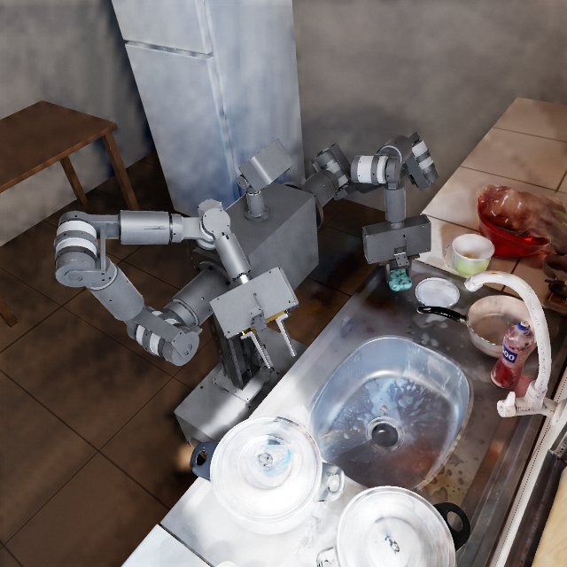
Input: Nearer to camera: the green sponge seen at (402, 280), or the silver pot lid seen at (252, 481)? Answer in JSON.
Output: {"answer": "silver pot lid"}
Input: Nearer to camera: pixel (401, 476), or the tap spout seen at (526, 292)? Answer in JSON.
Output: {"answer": "tap spout seen at (526, 292)"}
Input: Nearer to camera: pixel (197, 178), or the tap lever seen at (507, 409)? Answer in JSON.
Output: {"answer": "tap lever seen at (507, 409)"}
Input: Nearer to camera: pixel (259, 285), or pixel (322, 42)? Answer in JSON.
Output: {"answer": "pixel (259, 285)"}
